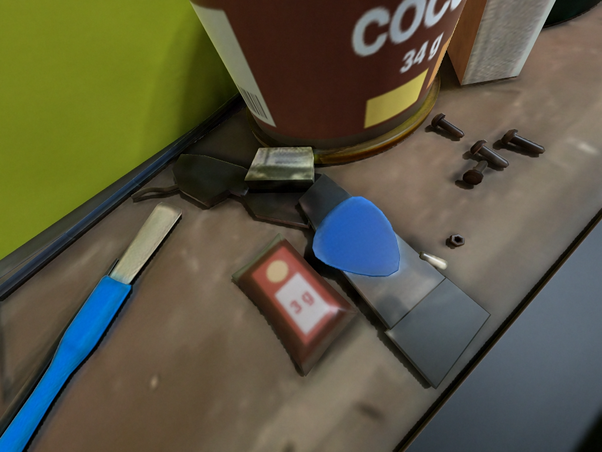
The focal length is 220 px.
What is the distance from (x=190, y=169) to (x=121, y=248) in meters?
0.050

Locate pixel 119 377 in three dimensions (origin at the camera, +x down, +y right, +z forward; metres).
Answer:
(0.054, -0.065, 0.078)

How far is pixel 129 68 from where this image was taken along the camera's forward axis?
0.115 meters

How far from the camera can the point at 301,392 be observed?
0.065 metres

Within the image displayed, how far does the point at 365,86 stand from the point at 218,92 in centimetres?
11.7

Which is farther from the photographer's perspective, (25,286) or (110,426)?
(25,286)

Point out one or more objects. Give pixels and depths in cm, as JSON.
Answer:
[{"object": "red packet", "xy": [297, 287], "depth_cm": 7.1}, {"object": "long dark blue strip", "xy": [97, 212], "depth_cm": 11.3}, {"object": "blue pick", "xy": [343, 245], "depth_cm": 7.5}, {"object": "blue brush", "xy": [83, 331], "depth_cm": 8.1}]

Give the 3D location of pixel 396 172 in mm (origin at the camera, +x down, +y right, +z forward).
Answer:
(-23, 40, 93)

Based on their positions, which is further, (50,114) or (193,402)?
(50,114)

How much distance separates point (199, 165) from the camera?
111 millimetres

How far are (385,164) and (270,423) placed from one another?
0.331ft

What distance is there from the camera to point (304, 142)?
98mm

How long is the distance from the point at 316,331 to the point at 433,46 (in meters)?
0.098

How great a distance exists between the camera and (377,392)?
61 mm

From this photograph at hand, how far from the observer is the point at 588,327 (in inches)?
2.22

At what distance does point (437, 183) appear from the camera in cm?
8.7

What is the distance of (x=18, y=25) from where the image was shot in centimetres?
8.7
